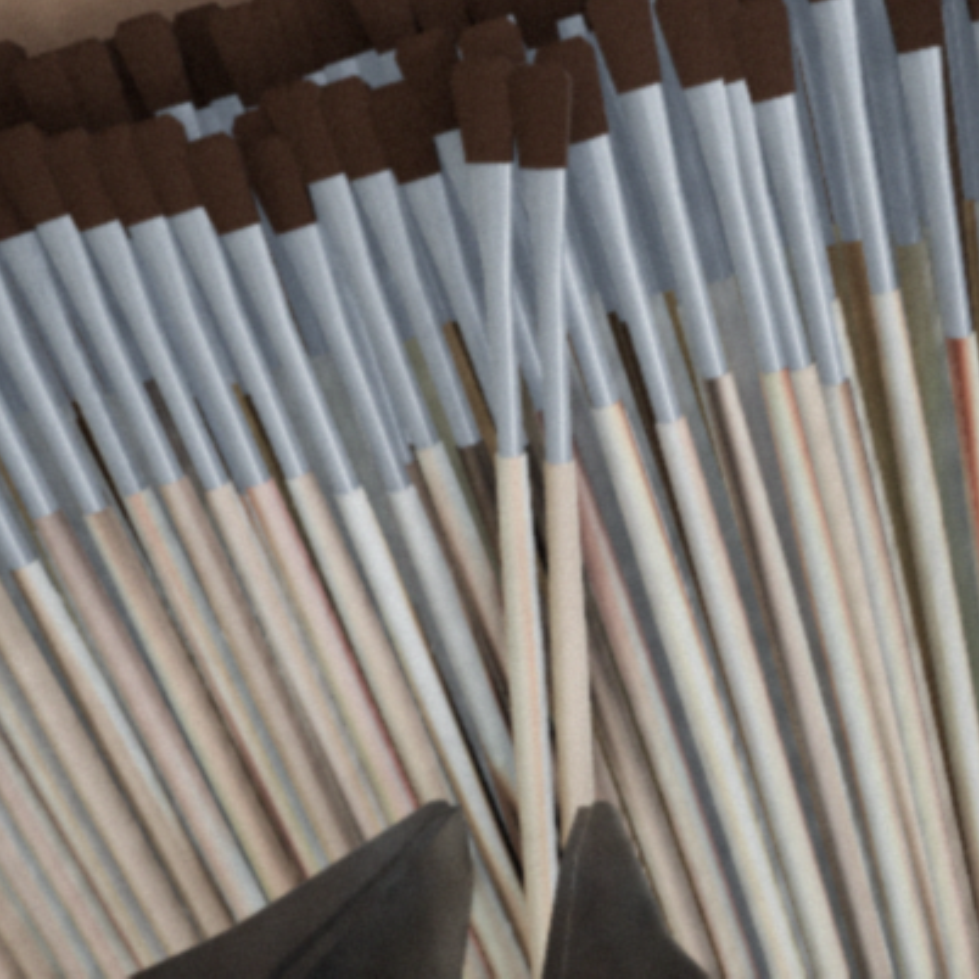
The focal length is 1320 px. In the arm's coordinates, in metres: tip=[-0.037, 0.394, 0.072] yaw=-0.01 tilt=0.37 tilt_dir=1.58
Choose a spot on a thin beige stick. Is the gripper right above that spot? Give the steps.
Thin beige stick: at (527, 690)
Going straight down, the gripper lands at: (563, 648)
Offset right in the image ≈ -0.004 m
Offset up in the image ≈ -0.006 m
Image right, in the arm's axes = (cos(yaw), sin(yaw)) = (cos(-0.01), sin(-0.01)) = (1.000, -0.010)
Image up, in the arm's axes = (-sin(yaw), cos(yaw)) = (0.010, 1.000)
Move = offset right × image right + offset up × image up = -0.004 × (1.000, -0.010) + (-0.006) × (0.010, 1.000) = (-0.004, -0.006) m
Target = tip + move = (-0.037, 0.394) + (-0.004, -0.006) = (-0.041, 0.388) m
Length of the move = √((-0.004)² + (-0.006)²) = 0.007 m
Lined up (within 0.02 m)? 0.007 < 0.02, so yes
